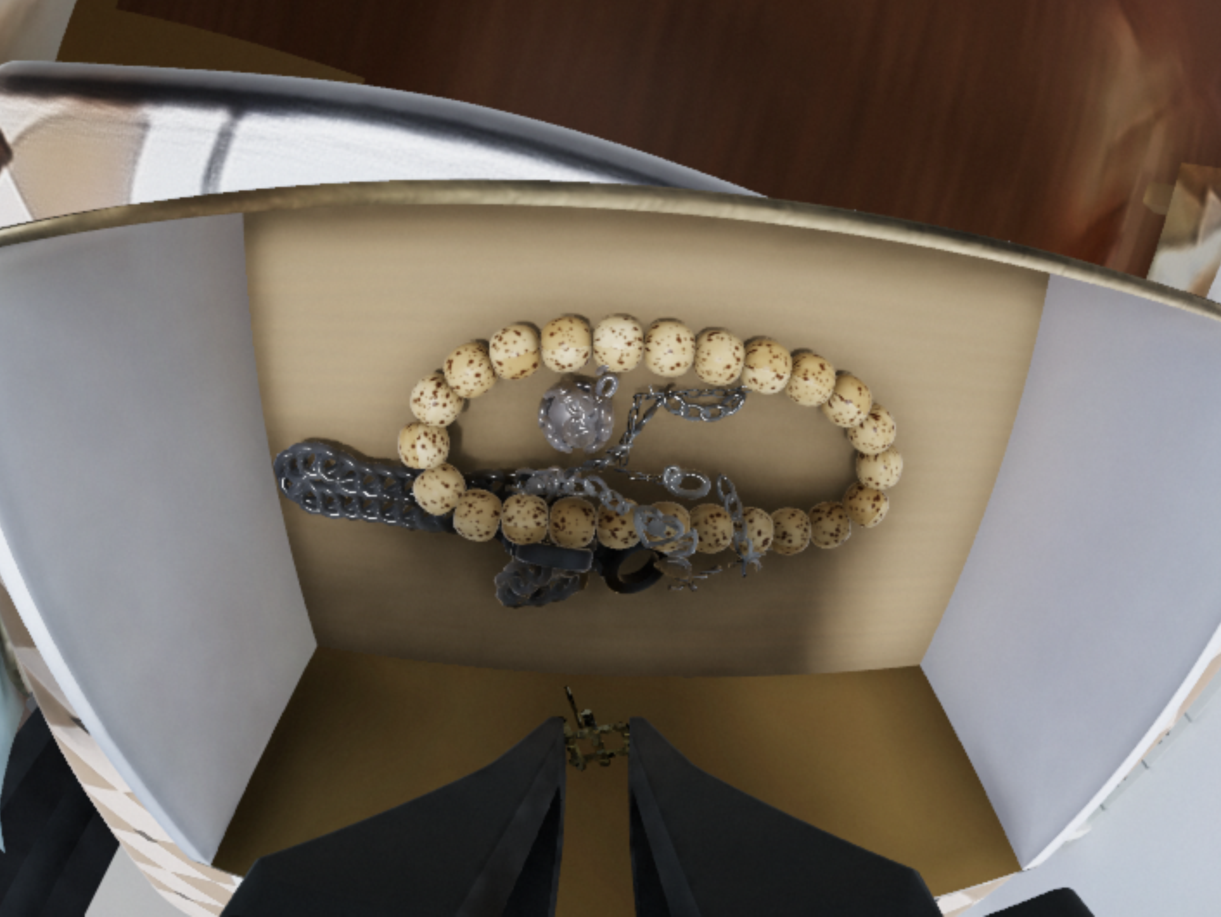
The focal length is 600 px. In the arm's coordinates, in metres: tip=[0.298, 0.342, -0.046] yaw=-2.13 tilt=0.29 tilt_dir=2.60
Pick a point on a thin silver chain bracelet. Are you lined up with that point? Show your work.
Thin silver chain bracelet: at (677, 561)
Going straight down, the gripper lands at: (598, 627)
Offset right in the picture ≈ 0.016 m
Offset up in the picture ≈ 0.029 m
Picture right, in the arm's axes = (cos(yaw), sin(yaw)) = (cos(-2.13), sin(-2.13)) = (-0.531, -0.848)
Picture up, in the arm's axes = (-sin(yaw), cos(yaw)) = (0.848, -0.531)
Move = offset right · picture right + offset up · picture up = 0.016 · (-0.531, -0.848) + 0.029 · (0.848, -0.531) = (0.016, -0.029) m
Goal = tip + move = (0.298, 0.342) + (0.016, -0.029) = (0.314, 0.313) m
Length of the move = √(0.016² + (-0.029)²) = 0.033 m
Lined up (within 0.02 m)? 0.033 ≥ 0.02, so no
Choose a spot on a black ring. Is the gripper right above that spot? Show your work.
Black ring: at (576, 559)
Going straight down, the gripper lands at: (598, 627)
Offset right in the picture ≈ -0.004 m
Offset up in the picture ≈ 0.032 m
Picture right, in the arm's axes = (cos(yaw), sin(yaw)) = (cos(-2.13), sin(-2.13)) = (-0.531, -0.848)
Picture up, in the arm's axes = (-sin(yaw), cos(yaw)) = (0.848, -0.531)
Move = offset right · picture right + offset up · picture up = -0.004 · (-0.531, -0.848) + 0.032 · (0.848, -0.531) = (0.029, -0.014) m
Goal = tip + move = (0.298, 0.342) + (0.029, -0.014) = (0.327, 0.328) m
Length of the move = √(0.029² + (-0.014)²) = 0.032 m
Lined up (within 0.02 m)? 0.032 ≥ 0.02, so no
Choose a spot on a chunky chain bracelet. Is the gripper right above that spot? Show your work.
Chunky chain bracelet: at (358, 492)
Going straight down, the gripper lands at: (598, 627)
Offset right in the picture ≈ -0.049 m
Offset up in the picture ≈ 0.039 m
Picture right, in the arm's axes = (cos(yaw), sin(yaw)) = (cos(-2.13), sin(-2.13)) = (-0.531, -0.848)
Picture up, in the arm's axes = (-sin(yaw), cos(yaw)) = (0.848, -0.531)
Move = offset right · picture right + offset up · picture up = -0.049 · (-0.531, -0.848) + 0.039 · (0.848, -0.531) = (0.059, 0.021) m
Goal = tip + move = (0.298, 0.342) + (0.059, 0.021) = (0.357, 0.363) m
Length of the move = √(0.059² + 0.021²) = 0.063 m
Lined up (within 0.02 m)? 0.063 ≥ 0.02, so no
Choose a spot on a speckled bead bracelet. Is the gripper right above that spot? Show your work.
Speckled bead bracelet: at (867, 433)
Going straight down, the gripper lands at: (598, 627)
Offset right in the picture ≈ 0.052 m
Offset up in the picture ≈ 0.055 m
Picture right, in the arm's axes = (cos(yaw), sin(yaw)) = (cos(-2.13), sin(-2.13)) = (-0.531, -0.848)
Picture up, in the arm's axes = (-sin(yaw), cos(yaw)) = (0.848, -0.531)
Move = offset right · picture right + offset up · picture up = 0.052 · (-0.531, -0.848) + 0.055 · (0.848, -0.531) = (0.019, -0.073) m
Goal = tip + move = (0.298, 0.342) + (0.019, -0.073) = (0.317, 0.269) m
Length of the move = √(0.019² + (-0.073)²) = 0.075 m
Lined up (within 0.02 m)? 0.075 ≥ 0.02, so no
